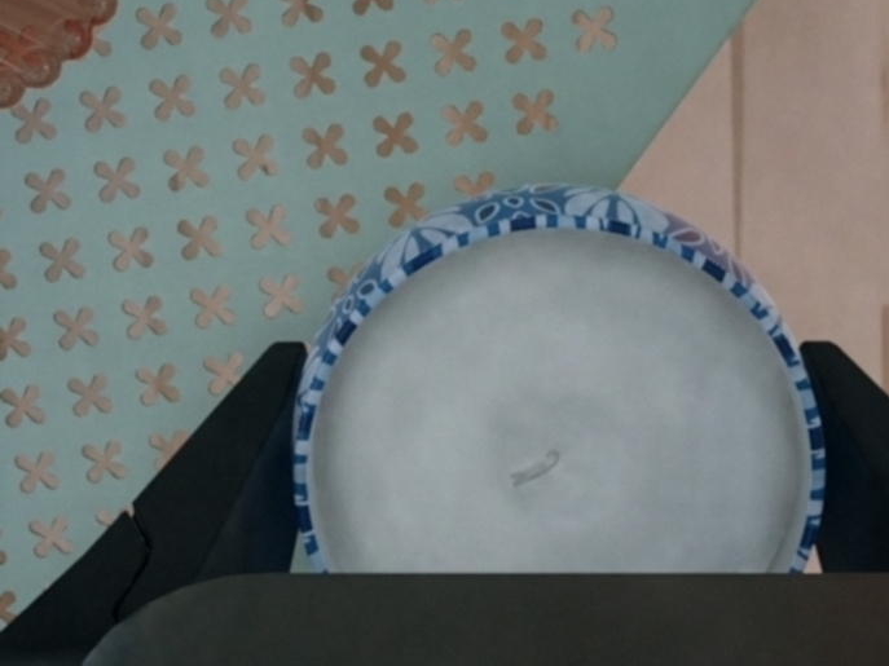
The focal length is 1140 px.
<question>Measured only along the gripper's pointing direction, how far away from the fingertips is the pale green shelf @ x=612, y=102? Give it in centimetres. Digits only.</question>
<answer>5.1</answer>
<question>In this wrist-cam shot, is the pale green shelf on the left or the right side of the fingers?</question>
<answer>right</answer>
